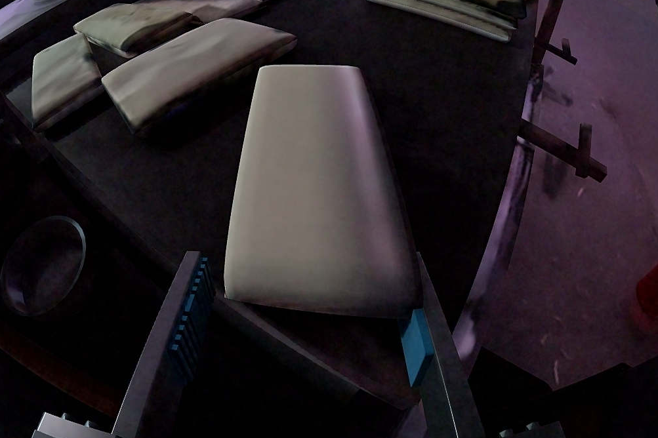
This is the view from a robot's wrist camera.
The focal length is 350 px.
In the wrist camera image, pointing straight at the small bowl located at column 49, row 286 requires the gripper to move down.
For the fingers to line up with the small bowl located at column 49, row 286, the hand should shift 25.3 centimetres to the left.
